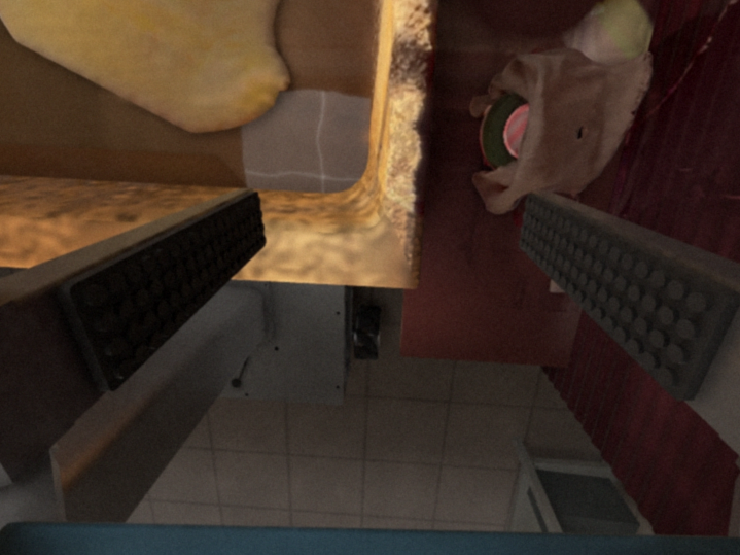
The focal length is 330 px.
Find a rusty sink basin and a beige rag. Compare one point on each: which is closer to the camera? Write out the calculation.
Rusty sink basin: pixel (388, 249), depth ≈ 24.3 cm
Beige rag: pixel (593, 92), depth ≈ 30.2 cm
Compare the depths: 24.3 < 30.2
Closer to the camera: rusty sink basin
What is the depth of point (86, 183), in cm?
32.3
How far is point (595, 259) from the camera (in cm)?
7.5
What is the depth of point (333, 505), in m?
1.487
